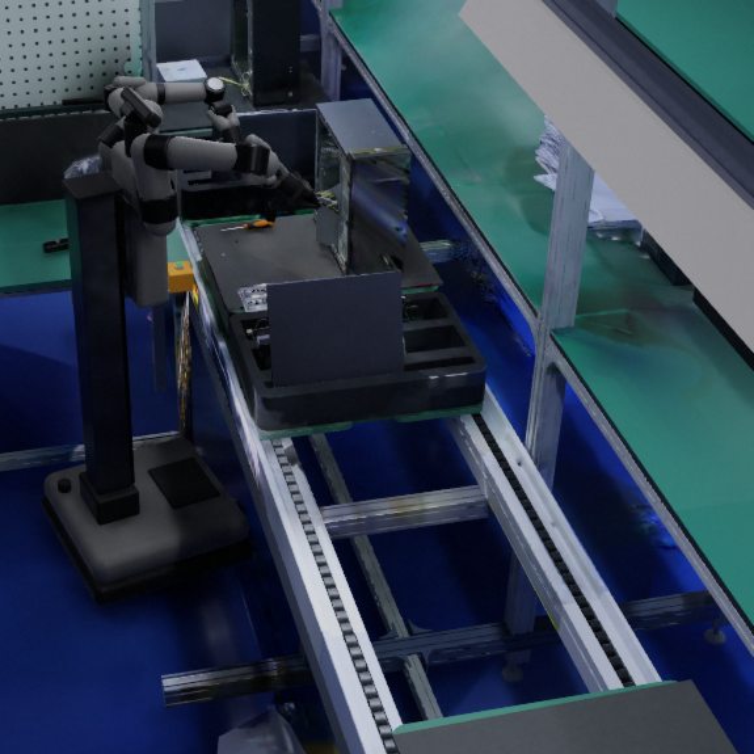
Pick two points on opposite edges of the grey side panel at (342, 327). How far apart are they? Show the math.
Physical size ≈ 33.3 cm
Opposite edges: (268, 336), (402, 321)
Size in pixels = √((402 − 268)² + (336 − 321)²) = 135 px
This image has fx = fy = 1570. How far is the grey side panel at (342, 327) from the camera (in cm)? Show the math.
Distance = focal length × physical size ÷ size in pixels = 1570 × 33.3 ÷ 135 = 387.3 cm
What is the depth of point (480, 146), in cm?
432.3
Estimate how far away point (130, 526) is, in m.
4.424
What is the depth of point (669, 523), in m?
3.041
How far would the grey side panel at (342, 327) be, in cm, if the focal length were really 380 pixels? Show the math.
Distance = focal length × physical size ÷ size in pixels = 380 × 33.3 ÷ 135 = 93.7 cm
